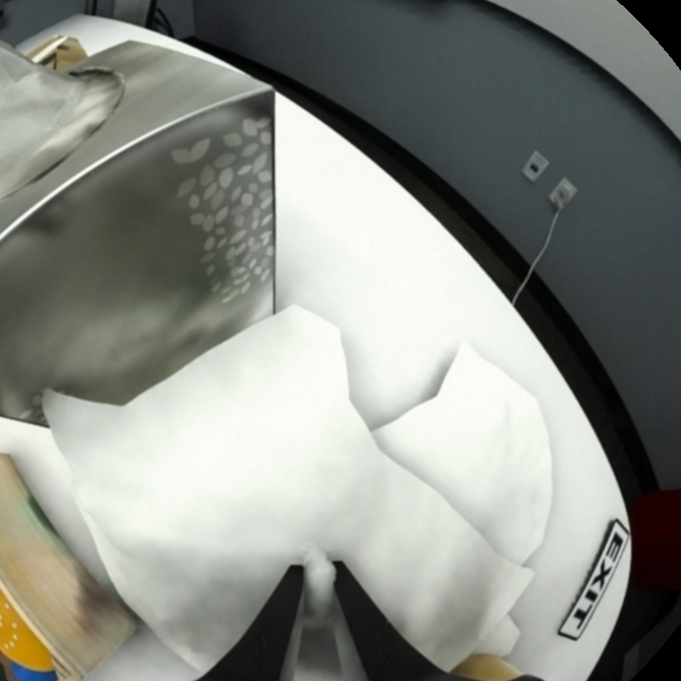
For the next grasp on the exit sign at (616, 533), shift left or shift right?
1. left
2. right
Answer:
2. right
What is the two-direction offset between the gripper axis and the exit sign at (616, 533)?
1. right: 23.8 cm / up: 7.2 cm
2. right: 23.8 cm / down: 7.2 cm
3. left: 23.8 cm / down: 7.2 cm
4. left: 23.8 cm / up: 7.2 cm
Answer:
2. right: 23.8 cm / down: 7.2 cm
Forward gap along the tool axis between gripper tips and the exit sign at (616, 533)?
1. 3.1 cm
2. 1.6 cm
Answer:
1. 3.1 cm
